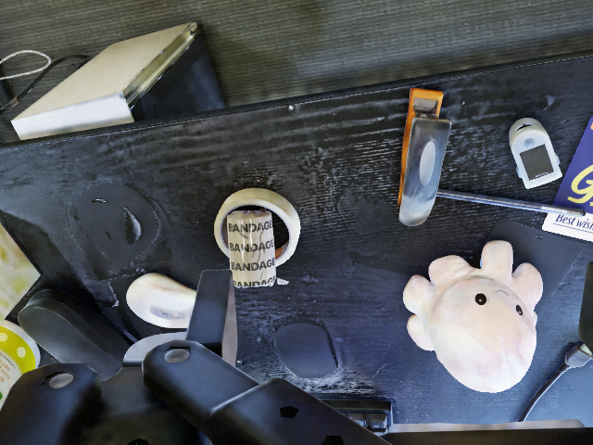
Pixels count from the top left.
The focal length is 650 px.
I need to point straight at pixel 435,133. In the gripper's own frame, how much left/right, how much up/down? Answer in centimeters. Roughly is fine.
Right 10 centimeters, down 5 centimeters.

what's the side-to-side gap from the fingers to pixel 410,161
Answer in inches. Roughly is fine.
Right 3 inches.

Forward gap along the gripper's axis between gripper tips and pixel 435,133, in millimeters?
401 millimeters.

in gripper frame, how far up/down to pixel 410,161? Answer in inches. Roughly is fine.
Down 3 inches.

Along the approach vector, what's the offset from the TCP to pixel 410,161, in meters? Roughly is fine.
0.41 meters.

